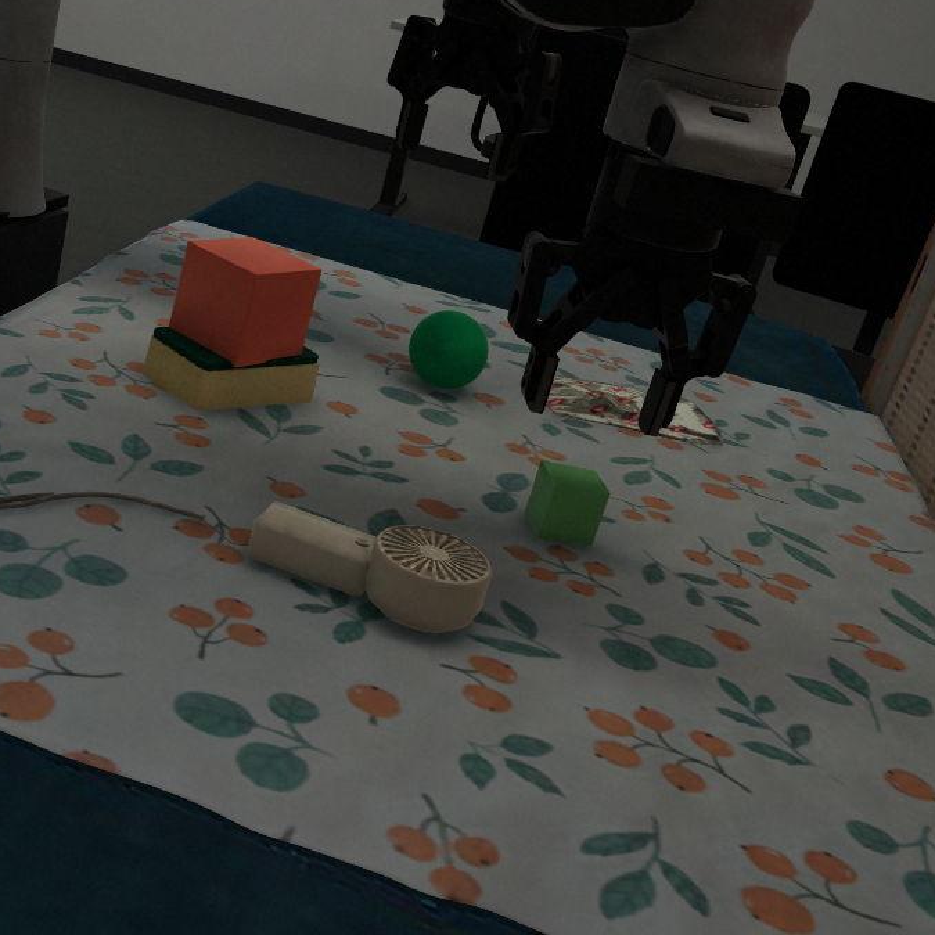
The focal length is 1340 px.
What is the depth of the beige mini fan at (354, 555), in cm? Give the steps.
Physical size ≈ 12.8 cm
Opposite edges: (254, 522), (484, 599)
Apparent size = √((484 - 254)² + (599 - 522)²) = 243 px
Distance from the camera = focal length × physical size / apparent size = 1340 × 12.8 / 243 = 70.6 cm
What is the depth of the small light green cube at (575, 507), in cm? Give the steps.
Physical size ≈ 4.9 cm
Opposite edges: (530, 493), (602, 515)
Apparent size = √((602 - 530)² + (515 - 493)²) = 75 px
Distance from the camera = focal length × physical size / apparent size = 1340 × 4.9 / 75 = 87.5 cm
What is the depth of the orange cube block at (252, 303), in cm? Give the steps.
Physical size ≈ 9.5 cm
Opposite edges: (178, 286), (310, 317)
Apparent size = √((310 - 178)² + (317 - 286)²) = 136 px
Distance from the camera = focal length × physical size / apparent size = 1340 × 9.5 / 136 = 93.6 cm
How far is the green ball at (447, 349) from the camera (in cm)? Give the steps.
Physical size ≈ 6.2 cm
Opposite edges: (408, 349), (488, 349)
Apparent size = 488 - 408 = 80 px
Distance from the camera = focal length × physical size / apparent size = 1340 × 6.2 / 80 = 103.8 cm
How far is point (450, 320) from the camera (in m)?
1.041
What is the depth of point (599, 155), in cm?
215.5
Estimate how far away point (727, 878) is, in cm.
55.8
